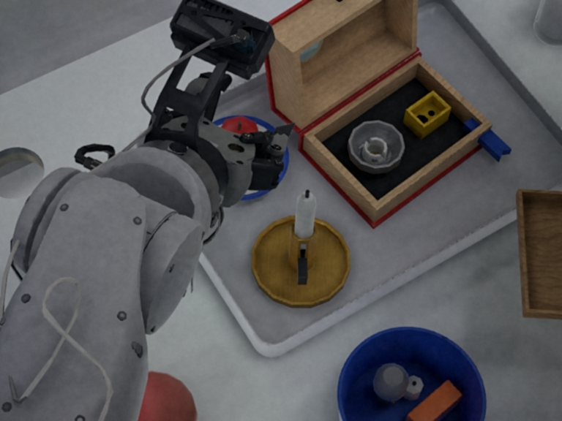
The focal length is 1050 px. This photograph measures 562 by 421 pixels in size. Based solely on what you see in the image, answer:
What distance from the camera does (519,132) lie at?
1083mm

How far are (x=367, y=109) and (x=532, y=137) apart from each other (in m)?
0.172

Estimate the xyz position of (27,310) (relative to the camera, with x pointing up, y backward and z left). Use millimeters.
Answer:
(-54, -565, 136)

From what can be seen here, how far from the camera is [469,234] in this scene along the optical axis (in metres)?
0.998

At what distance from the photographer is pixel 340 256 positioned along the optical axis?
1.008 metres

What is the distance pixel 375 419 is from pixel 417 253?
0.563ft

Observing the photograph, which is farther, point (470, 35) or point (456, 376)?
point (470, 35)

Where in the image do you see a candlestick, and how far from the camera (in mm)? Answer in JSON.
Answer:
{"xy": [319, 272], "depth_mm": 999}

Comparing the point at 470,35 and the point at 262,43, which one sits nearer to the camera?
the point at 262,43

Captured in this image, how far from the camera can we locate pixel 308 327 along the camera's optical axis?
0.949 metres

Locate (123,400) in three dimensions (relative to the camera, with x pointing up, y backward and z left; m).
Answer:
(-0.101, -0.554, 0.083)

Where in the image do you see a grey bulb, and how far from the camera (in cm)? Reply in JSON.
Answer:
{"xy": [390, 387], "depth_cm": 89.1}

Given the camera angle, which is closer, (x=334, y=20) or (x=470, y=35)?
(x=334, y=20)

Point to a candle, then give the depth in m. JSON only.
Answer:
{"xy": [305, 230], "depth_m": 0.929}

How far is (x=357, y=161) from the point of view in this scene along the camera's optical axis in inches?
40.47

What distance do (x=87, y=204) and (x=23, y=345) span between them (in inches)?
3.63

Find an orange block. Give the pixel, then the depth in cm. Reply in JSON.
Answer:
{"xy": [449, 396], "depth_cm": 91.6}

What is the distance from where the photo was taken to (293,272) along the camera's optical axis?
99.9cm

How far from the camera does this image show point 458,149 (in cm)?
103.6

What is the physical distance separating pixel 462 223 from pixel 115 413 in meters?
0.559

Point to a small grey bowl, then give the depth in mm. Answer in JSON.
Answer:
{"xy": [369, 126], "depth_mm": 1052}

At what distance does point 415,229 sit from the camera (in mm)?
1028
